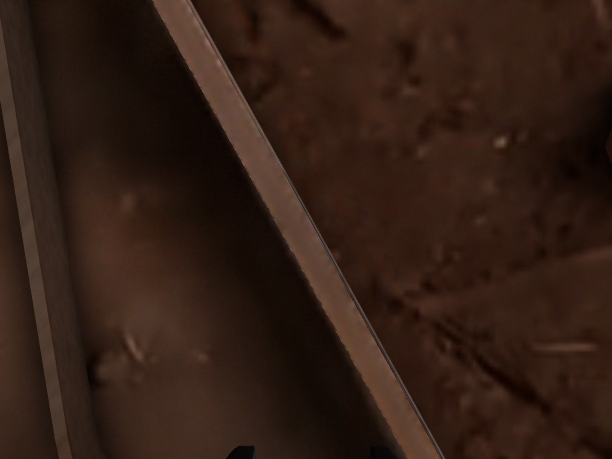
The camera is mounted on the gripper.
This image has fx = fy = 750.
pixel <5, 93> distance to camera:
17.2 centimetres
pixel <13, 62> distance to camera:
17.5 centimetres
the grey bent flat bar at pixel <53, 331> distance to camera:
17.4 centimetres
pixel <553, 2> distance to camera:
19.5 centimetres
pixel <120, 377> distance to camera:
19.3 centimetres
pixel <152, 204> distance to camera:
19.2 centimetres
